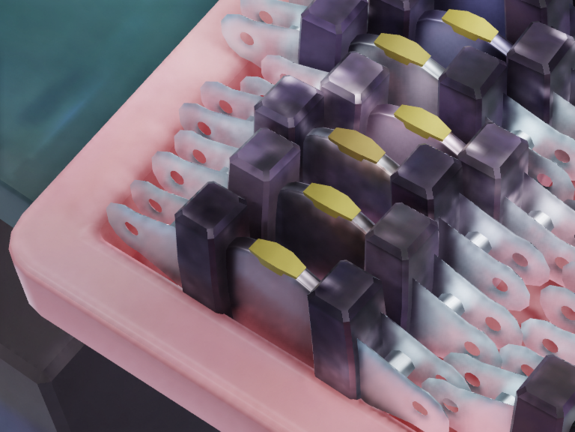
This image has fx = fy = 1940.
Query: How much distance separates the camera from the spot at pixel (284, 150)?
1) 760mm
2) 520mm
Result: 2) 520mm
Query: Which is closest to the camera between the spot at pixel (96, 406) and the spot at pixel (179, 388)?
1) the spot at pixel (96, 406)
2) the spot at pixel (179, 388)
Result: 2) the spot at pixel (179, 388)
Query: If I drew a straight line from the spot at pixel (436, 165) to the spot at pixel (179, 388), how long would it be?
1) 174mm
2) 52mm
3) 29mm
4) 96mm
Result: 4) 96mm
